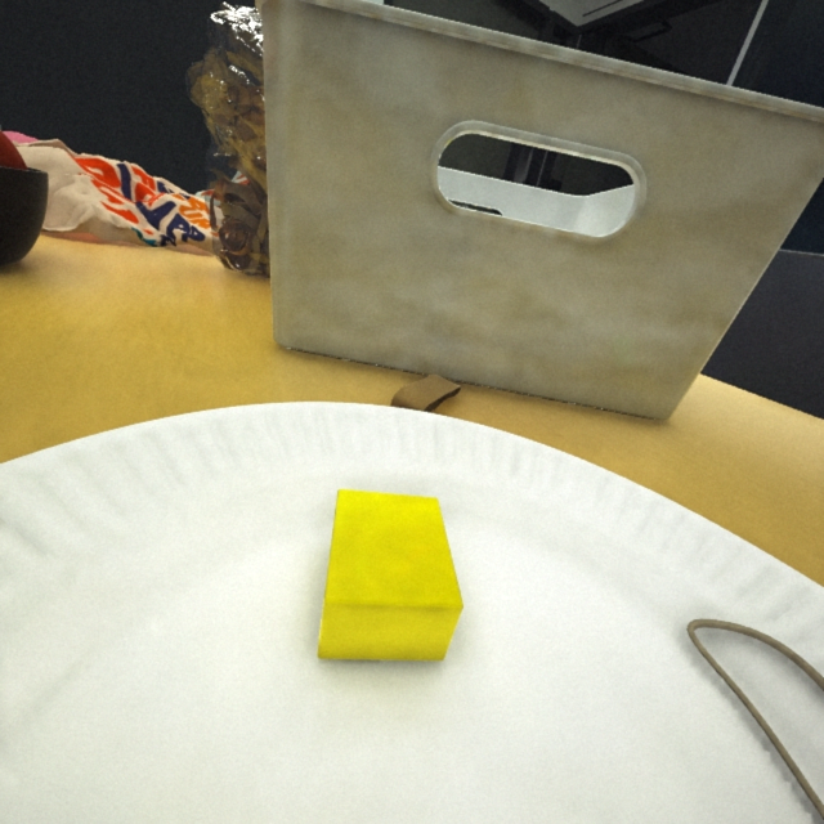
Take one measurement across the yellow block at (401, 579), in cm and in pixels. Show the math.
True size ≈ 2.6 cm
Edge pixels: (327, 573), (458, 585)
Apparent size = √((458 − 327)² + (585 − 573)²) = 132 px
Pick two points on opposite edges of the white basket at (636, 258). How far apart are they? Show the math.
True size ≈ 26.0 cm
Edge pixels: (266, 163), (771, 261)
Apparent size = √((771 − 266)² + (261 − 163)²) = 514 px
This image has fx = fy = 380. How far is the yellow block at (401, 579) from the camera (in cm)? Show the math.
Depth = focal length × true size ÷ apparent size = 380 × 2.6 ÷ 132 = 7.5 cm
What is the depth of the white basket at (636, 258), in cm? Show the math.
Depth = focal length × true size ÷ apparent size = 380 × 26.0 ÷ 514 = 19.2 cm
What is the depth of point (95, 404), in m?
0.144
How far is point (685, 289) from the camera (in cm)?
20.4
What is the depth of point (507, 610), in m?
0.094
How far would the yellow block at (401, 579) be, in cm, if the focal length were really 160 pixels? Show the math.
Depth = focal length × true size ÷ apparent size = 160 × 2.6 ÷ 132 = 3.2 cm
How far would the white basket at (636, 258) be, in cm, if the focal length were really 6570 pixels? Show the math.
Depth = focal length × true size ÷ apparent size = 6570 × 26.0 ÷ 514 = 332.3 cm
